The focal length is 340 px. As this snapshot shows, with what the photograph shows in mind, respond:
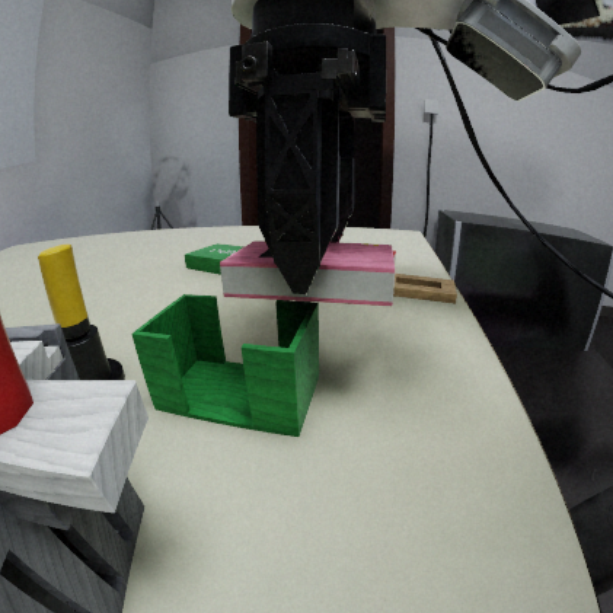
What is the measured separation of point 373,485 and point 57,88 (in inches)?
81.97

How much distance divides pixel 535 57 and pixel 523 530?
17.4 cm

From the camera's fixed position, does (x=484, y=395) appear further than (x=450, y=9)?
Yes

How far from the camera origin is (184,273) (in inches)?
15.15

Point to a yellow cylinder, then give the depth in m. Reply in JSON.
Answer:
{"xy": [69, 294], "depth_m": 0.152}

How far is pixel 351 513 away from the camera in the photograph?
0.356 feet

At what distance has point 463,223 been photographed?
1.46 metres

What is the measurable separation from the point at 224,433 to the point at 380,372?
96 mm

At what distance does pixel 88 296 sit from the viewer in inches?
12.96

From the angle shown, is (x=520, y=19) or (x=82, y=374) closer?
(x=520, y=19)

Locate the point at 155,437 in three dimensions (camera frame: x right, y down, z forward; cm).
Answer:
(-7.5, 6.3, 14.5)

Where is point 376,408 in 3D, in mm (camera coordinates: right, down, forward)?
(35, 52, 164)

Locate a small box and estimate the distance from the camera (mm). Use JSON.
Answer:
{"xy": [169, 344], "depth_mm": 142}

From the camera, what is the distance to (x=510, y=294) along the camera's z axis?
1.54 metres

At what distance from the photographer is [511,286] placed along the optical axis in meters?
1.52

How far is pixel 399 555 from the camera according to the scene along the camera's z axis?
0.295 ft

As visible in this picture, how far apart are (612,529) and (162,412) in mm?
347

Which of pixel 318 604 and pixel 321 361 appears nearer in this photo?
pixel 318 604

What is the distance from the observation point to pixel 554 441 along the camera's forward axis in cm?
98.4

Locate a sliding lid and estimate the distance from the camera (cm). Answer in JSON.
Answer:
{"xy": [83, 433], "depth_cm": 4.1}
